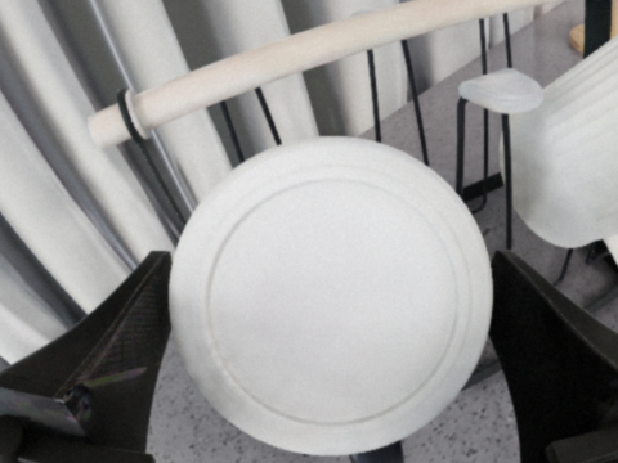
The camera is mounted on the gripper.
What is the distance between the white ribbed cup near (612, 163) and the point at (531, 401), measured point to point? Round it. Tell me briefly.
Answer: They're about 3 inches apart.
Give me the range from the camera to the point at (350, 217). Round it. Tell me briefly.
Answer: The point at (350, 217) sits about 4 inches away.
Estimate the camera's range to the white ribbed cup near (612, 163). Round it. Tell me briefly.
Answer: The depth is 5 inches.
